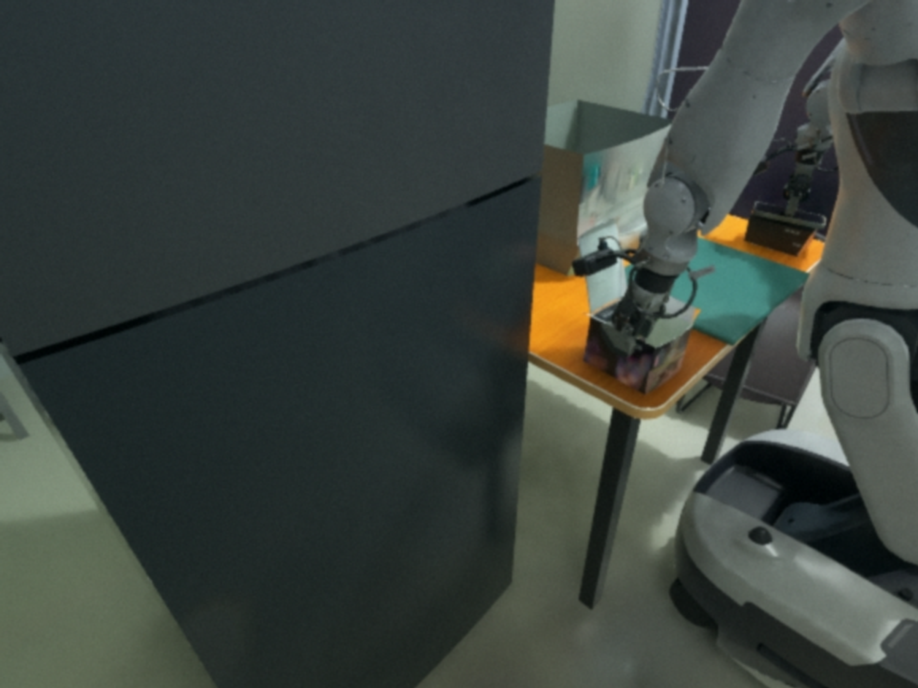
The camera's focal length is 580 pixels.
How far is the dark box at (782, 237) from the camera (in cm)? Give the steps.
True size: about 15.0 cm
Opposite edges: (746, 229), (809, 243)
Size in pixels = sqrt((809 - 746)^2 + (243 - 229)^2) = 65 px
Distance from the camera = focal length * true size / size in pixels = 580 * 15.0 / 65 = 133.8 cm
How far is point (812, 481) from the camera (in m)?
1.46
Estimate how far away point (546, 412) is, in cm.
211.1
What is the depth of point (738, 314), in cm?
116.2
